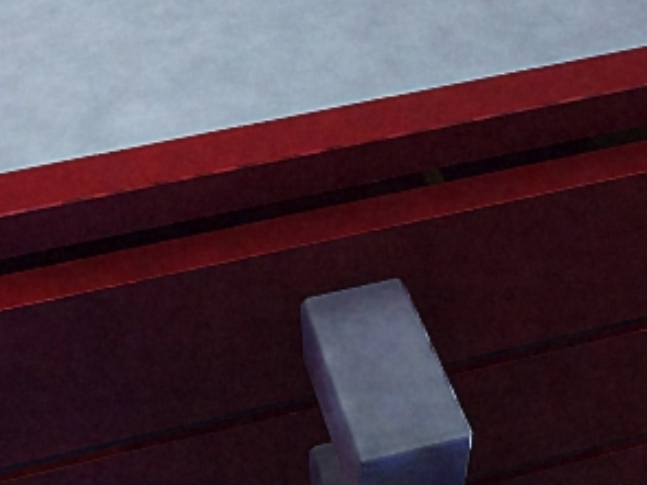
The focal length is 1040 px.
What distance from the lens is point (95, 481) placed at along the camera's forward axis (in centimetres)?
14.8

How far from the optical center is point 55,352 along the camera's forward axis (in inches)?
5.03

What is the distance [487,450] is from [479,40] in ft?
0.23

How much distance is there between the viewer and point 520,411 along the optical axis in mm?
166

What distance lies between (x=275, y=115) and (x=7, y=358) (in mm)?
45

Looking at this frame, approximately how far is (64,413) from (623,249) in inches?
3.11

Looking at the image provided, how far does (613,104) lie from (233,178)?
49 millimetres

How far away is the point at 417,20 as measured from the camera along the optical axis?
0.14 m

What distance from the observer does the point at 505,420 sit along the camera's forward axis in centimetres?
16.7

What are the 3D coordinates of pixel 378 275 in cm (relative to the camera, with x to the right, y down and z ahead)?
(0.7, 0.4, 13.5)

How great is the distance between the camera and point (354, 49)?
14.1 cm

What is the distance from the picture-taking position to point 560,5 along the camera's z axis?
0.482 ft

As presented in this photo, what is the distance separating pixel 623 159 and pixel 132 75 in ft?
0.21

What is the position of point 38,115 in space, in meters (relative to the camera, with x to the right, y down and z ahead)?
(-0.036, -0.016, 0.133)

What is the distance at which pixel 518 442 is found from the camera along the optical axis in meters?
0.17

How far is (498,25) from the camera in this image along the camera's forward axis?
0.472 feet

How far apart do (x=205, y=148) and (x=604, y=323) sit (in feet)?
0.22

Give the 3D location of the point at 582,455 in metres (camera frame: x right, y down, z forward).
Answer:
(0.046, 0.038, 0.183)
